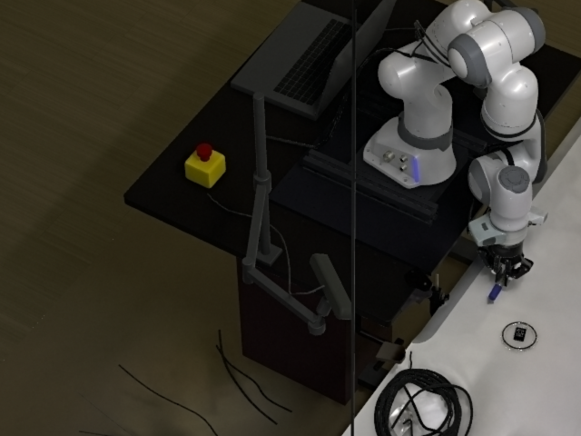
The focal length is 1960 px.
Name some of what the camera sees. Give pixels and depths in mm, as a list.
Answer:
- emergency stop box [209, 172]: 4710 mm
- laptop [281, 64]: 5004 mm

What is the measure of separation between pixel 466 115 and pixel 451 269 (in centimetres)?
83.0

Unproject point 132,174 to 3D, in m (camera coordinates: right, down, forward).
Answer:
(-0.475, -0.129, 5.877)

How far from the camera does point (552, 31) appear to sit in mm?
6249

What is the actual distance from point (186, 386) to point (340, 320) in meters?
0.572

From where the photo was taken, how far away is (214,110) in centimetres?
493.0

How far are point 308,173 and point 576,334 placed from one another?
2.491 feet

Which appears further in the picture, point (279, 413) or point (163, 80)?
point (163, 80)

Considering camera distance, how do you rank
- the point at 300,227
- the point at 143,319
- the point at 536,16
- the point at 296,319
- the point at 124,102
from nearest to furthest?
1. the point at 536,16
2. the point at 300,227
3. the point at 296,319
4. the point at 143,319
5. the point at 124,102

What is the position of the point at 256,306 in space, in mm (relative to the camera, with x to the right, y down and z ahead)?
(-90, 234, 5189)

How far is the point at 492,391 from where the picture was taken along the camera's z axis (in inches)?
174.22

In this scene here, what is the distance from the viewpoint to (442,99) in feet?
14.819

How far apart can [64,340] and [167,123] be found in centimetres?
87.4

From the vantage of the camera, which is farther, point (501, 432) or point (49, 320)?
point (49, 320)

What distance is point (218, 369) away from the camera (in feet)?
17.679

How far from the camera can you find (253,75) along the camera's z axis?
4.980 m

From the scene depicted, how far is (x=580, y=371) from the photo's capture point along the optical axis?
4.457 m

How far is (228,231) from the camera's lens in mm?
4663
